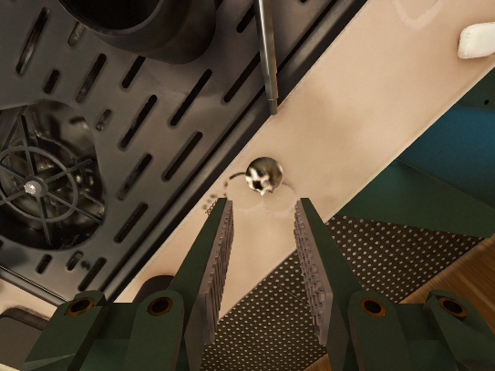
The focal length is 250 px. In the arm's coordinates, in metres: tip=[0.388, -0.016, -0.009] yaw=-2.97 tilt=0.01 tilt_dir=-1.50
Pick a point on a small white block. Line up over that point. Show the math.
Small white block: pixel (478, 38)
Going straight down, the gripper lands at: (263, 192)
Offset right in the image ≈ 0.118 m
Offset up in the image ≈ 0.092 m
Image right, in the arm's axes = (cos(yaw), sin(yaw)) = (cos(-2.97), sin(-2.97)) = (-0.985, -0.171)
Image up, in the arm's axes = (-sin(yaw), cos(yaw)) = (0.171, -0.985)
Move = offset right · image right + offset up · image up = 0.118 · (-0.985, -0.171) + 0.092 · (0.171, -0.985) = (-0.100, -0.111) m
New position = tip + move = (0.388, -0.016) + (-0.100, -0.111) = (0.288, -0.127) m
Length of the move = √((-0.100)² + (-0.111)²) = 0.149 m
Lined up already (within 0.02 m)? 0.149 ≥ 0.02, so no
